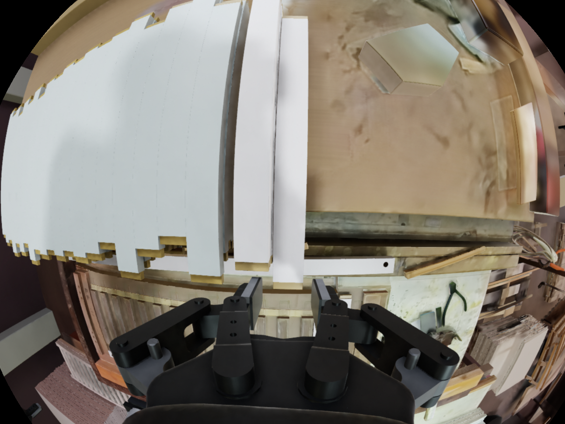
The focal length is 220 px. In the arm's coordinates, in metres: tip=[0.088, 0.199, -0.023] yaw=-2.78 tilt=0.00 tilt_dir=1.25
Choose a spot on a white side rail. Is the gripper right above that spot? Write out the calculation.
White side rail: at (318, 265)
Spot straight below the gripper: (287, 285)
Gap right in the picture ≈ 0.039 m
Gap up in the picture ≈ -0.021 m, after correcting for the viewing angle (in raw pixels, the point is above the landing spot)
Picture right, in the arm's axes = (cos(yaw), sin(yaw)) = (cos(-2.78), sin(-2.78)) = (-0.935, -0.354)
Picture up, in the arm's axes = (-sin(yaw), cos(yaw)) = (0.354, -0.935)
Move = gap right × picture right + gap up × picture up = 0.039 × (-0.935, -0.354) + (-0.021) × (0.354, -0.935) = (-0.044, 0.006) m
Target = tip + move = (0.088, 0.199) + (-0.044, 0.006) = (0.044, 0.205) m
Length of the move = √((-0.044)² + 0.006²) = 0.044 m
Lined up (within 0.02 m)? 0.044 ≥ 0.02, so no
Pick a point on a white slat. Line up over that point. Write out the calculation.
White slat: at (290, 88)
Spot straight below the gripper: (287, 285)
Gap right in the picture ≈ -0.002 m
Gap up in the picture ≈ 0.150 m
Picture right, in the arm's axes = (cos(yaw), sin(yaw)) = (cos(-2.78), sin(-2.78)) = (-0.935, -0.354)
Picture up, in the arm's axes = (-sin(yaw), cos(yaw)) = (0.354, -0.935)
Move = gap right × picture right + gap up × picture up = -0.002 × (-0.935, -0.354) + 0.150 × (0.354, -0.935) = (0.055, -0.140) m
Target = tip + move = (0.088, 0.199) + (0.055, -0.140) = (0.143, 0.059) m
Length of the move = √(0.055² + (-0.140)²) = 0.150 m
Lined up before moving (within 0.02 m)? 0.150 ≥ 0.02, so no
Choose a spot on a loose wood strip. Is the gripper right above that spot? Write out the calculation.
Loose wood strip: at (422, 270)
Spot straight below the gripper: (287, 285)
Gap right in the picture ≈ 0.215 m
Gap up in the picture ≈ -0.034 m, after correcting for the viewing angle (in raw pixels, the point is above the landing spot)
Picture right, in the arm's axes = (cos(yaw), sin(yaw)) = (cos(-2.78), sin(-2.78)) = (-0.935, -0.354)
Picture up, in the arm's axes = (-sin(yaw), cos(yaw)) = (0.354, -0.935)
Move = gap right × picture right + gap up × picture up = 0.215 × (-0.935, -0.354) + (-0.034) × (0.354, -0.935) = (-0.213, -0.044) m
Target = tip + move = (0.088, 0.199) + (-0.213, -0.044) = (-0.125, 0.155) m
Length of the move = √((-0.213)² + (-0.044)²) = 0.217 m
Lined up (within 0.02 m)? 0.217 ≥ 0.02, so no
